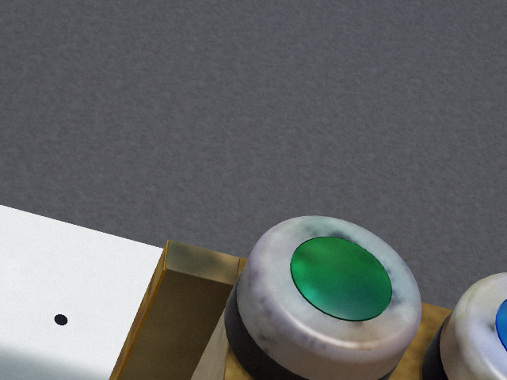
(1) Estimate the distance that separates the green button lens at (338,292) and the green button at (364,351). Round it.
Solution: 1 inch.
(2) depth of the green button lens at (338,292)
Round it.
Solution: 25 inches.
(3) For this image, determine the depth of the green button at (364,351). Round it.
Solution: 25 inches.
